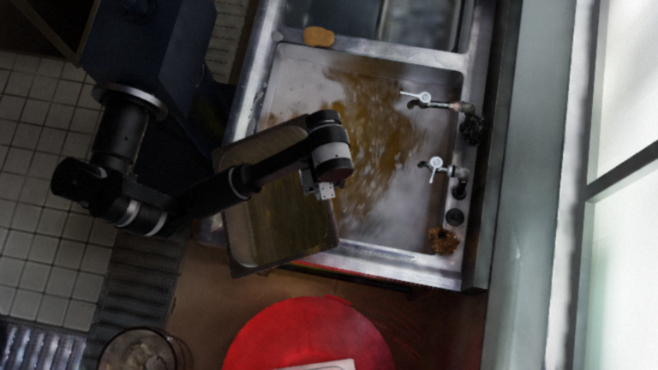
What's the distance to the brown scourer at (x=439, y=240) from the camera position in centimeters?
The distance from the camera to the brown scourer at (x=439, y=240) is 137 cm.
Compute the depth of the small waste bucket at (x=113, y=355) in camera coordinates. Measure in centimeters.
The depth of the small waste bucket at (x=113, y=355) is 191 cm.
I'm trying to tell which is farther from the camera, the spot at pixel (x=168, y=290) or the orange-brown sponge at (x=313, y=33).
Out of the spot at pixel (x=168, y=290) and the orange-brown sponge at (x=313, y=33), the one further from the camera is the spot at pixel (x=168, y=290).
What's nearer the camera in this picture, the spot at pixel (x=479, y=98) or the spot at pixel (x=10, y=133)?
Between the spot at pixel (x=10, y=133) and the spot at pixel (x=479, y=98), the nearer to the camera turns out to be the spot at pixel (x=479, y=98).
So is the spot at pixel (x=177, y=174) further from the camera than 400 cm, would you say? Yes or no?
No.
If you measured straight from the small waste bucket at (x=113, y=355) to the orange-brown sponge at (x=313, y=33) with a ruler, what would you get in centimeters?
The 3D distance between the small waste bucket at (x=113, y=355) and the orange-brown sponge at (x=313, y=33) comes to 126 cm.
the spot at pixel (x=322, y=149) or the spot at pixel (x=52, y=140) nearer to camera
Of the spot at pixel (x=52, y=140) and the spot at pixel (x=322, y=149), the one nearer the lens is the spot at pixel (x=322, y=149).
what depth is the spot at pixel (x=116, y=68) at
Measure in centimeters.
The estimated depth of the spot at pixel (x=116, y=68) from the camera is 119 cm.
